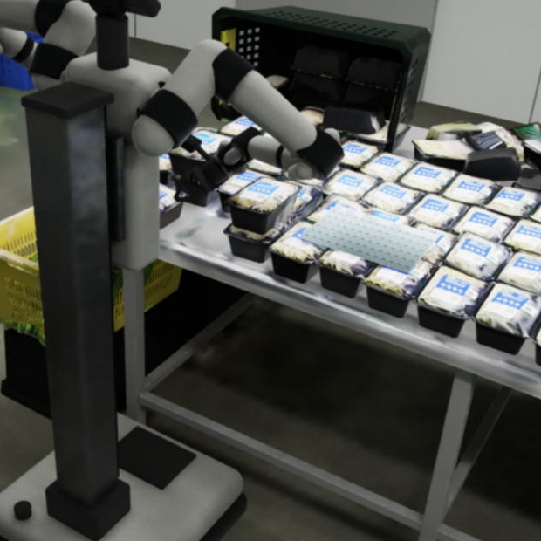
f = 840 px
**From this vantage point, how far off is the surface at x=352, y=492? Report lengths in m. Roughly is fine. Answer in JSON.**
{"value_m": 2.1}

**Estimate how far from the lens the sprout pack at x=441, y=295 is. Report lengths in m. Roughly is fine. Answer in JSON.**
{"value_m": 1.8}

**The surface at x=236, y=354 — depth? Report lengths in m. Roughly is fine. Answer in JSON.**
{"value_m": 2.9}

**Camera-wise, the surface at x=260, y=102 or the surface at x=421, y=241, which is closer? Answer in JSON.**
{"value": "surface at x=260, y=102"}

**which one closer to camera, the surface at x=414, y=396 or the surface at x=262, y=508? Answer in JSON.**
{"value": "surface at x=262, y=508"}

